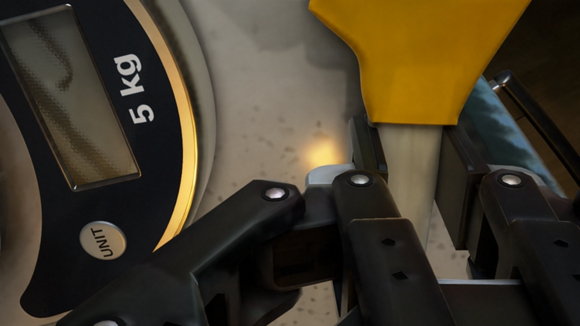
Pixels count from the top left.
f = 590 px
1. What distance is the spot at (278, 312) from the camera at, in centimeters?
It's about 12.6 cm away.
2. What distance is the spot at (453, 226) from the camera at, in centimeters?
It's about 14.7 cm away.
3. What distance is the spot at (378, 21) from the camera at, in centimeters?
It's about 14.4 cm away.
